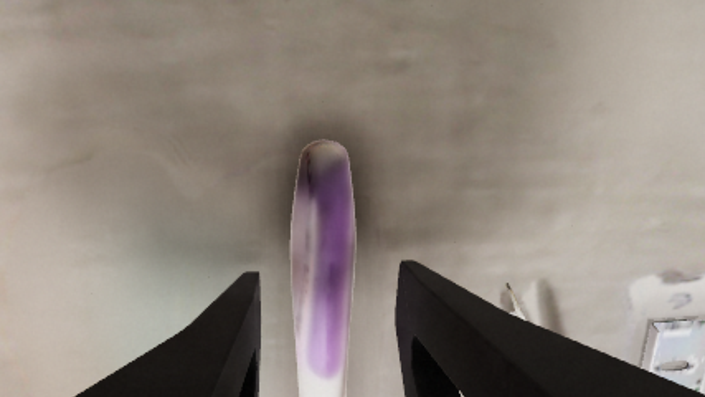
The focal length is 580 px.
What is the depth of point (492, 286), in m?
0.129
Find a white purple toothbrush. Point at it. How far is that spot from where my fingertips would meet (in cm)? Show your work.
Where the fingertips would meet: pixel (327, 295), depth ~ 11.1 cm
White purple toothbrush: pixel (332, 286), depth ~ 11.3 cm
Ahead = object depth - fingertip depth = 11.3 - 11.1 = 0.2 cm
Right of the fingertips ~ 0.1 cm
Down from the fingertips ~ -0.1 cm
Straight-line distance = sqrt(ahead**2 + right**2 + down**2) = sqrt(0.2**2 + 0.1**2 + (-0.1)**2) = 0.2 cm
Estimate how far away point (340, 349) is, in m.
0.122
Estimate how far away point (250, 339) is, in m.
0.088
